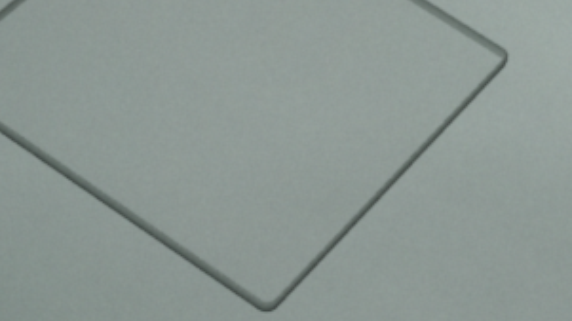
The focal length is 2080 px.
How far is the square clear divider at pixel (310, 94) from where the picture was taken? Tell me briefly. Approximately 24.8 centimeters.
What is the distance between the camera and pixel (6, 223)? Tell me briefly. 23.4 centimeters or so.
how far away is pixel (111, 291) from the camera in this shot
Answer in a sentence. Its depth is about 23.0 centimeters.
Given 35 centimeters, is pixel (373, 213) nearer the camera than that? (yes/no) Yes.
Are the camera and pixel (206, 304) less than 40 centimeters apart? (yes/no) Yes.
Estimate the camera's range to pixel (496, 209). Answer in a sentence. The depth is 24.4 centimeters.
